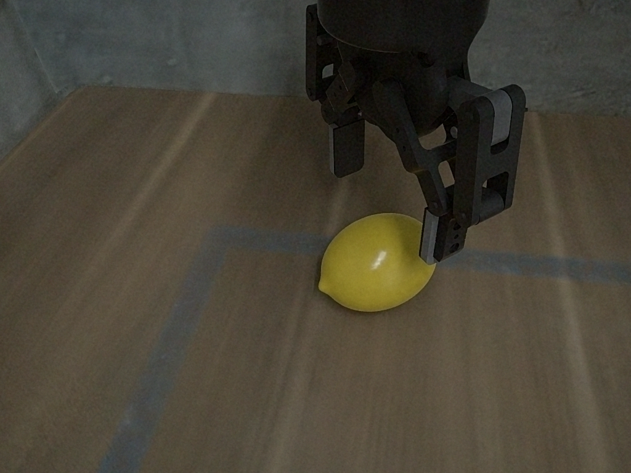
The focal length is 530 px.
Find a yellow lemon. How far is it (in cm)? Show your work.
Pixel: (391, 268)
Edge pixels: (358, 219), (388, 309)
Apparent size = √((388 - 358)² + (309 - 219)²) = 95 px
Physical size ≈ 6.0 cm
Distance from the camera = focal length · physical size / apparent size = 530 · 6.0 / 95 = 33.5 cm
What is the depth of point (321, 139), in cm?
51.5
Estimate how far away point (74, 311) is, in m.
0.37
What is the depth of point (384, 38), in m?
0.21
